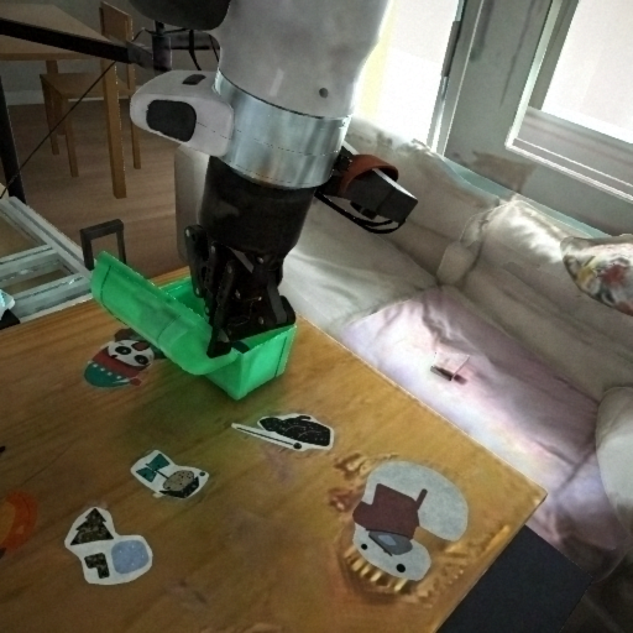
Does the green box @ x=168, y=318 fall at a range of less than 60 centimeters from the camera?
yes

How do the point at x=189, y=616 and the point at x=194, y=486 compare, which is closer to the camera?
The point at x=189, y=616 and the point at x=194, y=486 differ in depth, and the closer of them is the point at x=189, y=616.

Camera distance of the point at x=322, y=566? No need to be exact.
From the lens, the point at x=322, y=566 is about 42 centimeters away.

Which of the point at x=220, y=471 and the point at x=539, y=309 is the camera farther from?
Of the point at x=220, y=471 and the point at x=539, y=309, the more distant from the viewpoint is the point at x=539, y=309.

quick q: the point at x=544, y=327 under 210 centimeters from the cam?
yes

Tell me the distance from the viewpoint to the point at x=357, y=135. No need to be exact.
The range from the camera to the point at x=357, y=135 is 212 centimeters.

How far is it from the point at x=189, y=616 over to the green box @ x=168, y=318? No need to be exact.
The distance of the point at x=189, y=616 from the green box @ x=168, y=318 is about 22 centimeters.

